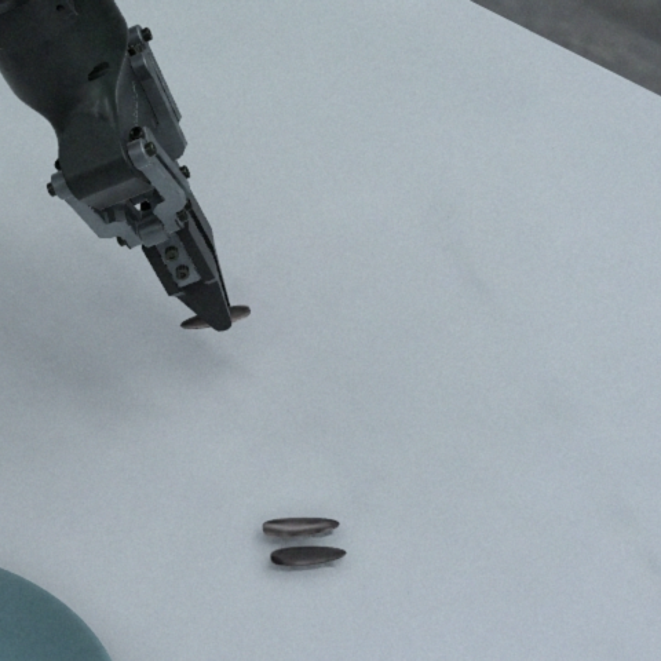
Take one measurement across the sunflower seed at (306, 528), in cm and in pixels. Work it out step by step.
Physical size ≈ 2.8 cm
Endpoints: (263, 528), (336, 528)
Size in the image = 336 - 263 = 73 px
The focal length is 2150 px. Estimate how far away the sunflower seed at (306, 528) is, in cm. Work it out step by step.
Depth = focal length * physical size / size in the image = 2150 * 2.8 / 73 = 82.5 cm
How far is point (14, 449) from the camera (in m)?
0.86
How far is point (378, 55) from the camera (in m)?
1.11
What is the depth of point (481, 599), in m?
0.79
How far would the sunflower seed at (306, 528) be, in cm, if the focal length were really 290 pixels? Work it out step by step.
Depth = focal length * physical size / size in the image = 290 * 2.8 / 73 = 11.1 cm
